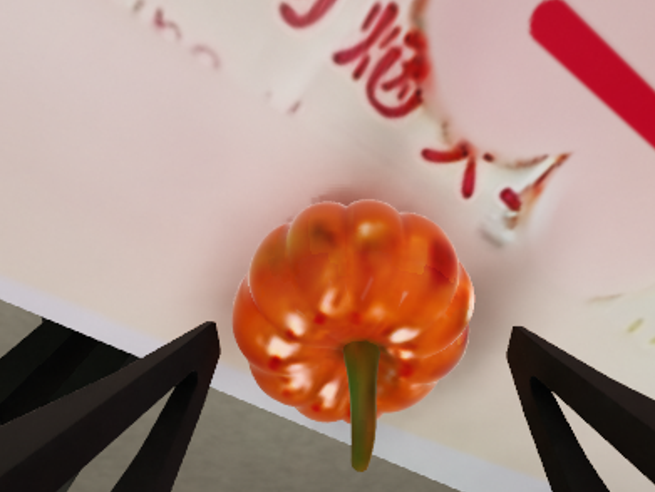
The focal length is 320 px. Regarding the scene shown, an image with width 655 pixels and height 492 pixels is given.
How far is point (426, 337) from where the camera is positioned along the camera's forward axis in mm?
96

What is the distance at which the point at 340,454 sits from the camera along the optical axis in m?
1.575

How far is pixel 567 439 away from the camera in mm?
85

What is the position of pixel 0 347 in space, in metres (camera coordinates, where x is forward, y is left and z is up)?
(1.306, 1.086, -0.317)

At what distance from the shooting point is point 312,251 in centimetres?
9.3

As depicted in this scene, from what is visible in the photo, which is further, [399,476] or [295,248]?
[399,476]

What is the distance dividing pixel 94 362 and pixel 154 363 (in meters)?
0.505

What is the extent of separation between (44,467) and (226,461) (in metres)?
1.833

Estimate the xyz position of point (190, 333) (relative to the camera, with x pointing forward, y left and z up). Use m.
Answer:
(0.104, 0.038, -0.024)

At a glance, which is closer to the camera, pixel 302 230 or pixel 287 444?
pixel 302 230

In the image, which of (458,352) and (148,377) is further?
(458,352)

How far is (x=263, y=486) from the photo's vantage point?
172.8cm

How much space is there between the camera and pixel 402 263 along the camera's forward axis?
92mm

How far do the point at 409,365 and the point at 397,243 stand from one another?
0.040 meters

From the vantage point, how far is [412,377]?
10.5cm

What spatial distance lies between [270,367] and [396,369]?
0.040 metres

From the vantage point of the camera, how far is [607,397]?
0.209 feet

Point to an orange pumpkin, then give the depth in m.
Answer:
(320, 300), 0.092 m
